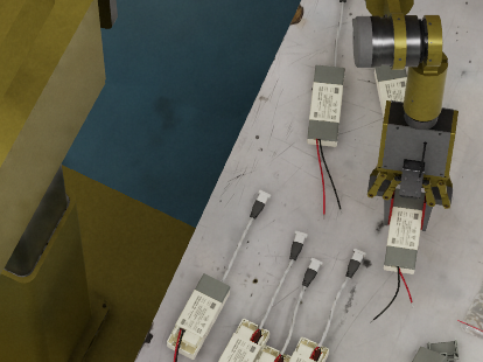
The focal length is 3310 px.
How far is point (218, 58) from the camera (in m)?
5.291
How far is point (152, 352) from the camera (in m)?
4.300
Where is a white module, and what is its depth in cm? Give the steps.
Position in the image: (331, 103)
Endpoints: (324, 121), (328, 84)
Size in the image = sqrt((328 - 324)^2 + (121 - 84)^2) = 37 px
Physical size: about 5.2 cm
Distance from the camera = focal length * physical size / size in the image = 3310 * 5.2 / 37 = 465.2 cm
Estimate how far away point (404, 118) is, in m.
4.124
